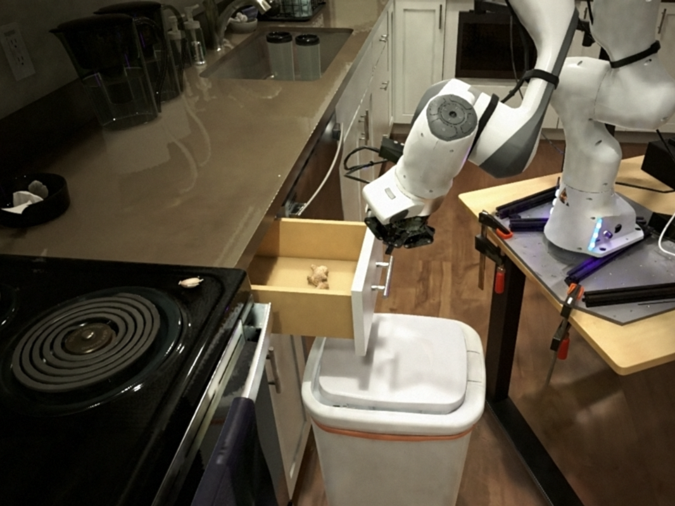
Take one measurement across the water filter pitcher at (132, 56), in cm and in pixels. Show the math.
Physical size ≈ 24.1 cm
Edge pixels: (82, 85), (165, 39)
Apparent size = √((165 − 82)² + (85 − 39)²) = 95 px
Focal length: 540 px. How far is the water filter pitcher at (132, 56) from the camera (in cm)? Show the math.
Depth = focal length × physical size ÷ apparent size = 540 × 24.1 ÷ 95 = 137.0 cm
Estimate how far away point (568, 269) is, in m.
1.189
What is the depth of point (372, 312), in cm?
109.1
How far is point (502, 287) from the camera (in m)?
1.396
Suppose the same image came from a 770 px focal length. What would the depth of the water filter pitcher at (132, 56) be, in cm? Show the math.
Depth = focal length × physical size ÷ apparent size = 770 × 24.1 ÷ 95 = 195.3 cm
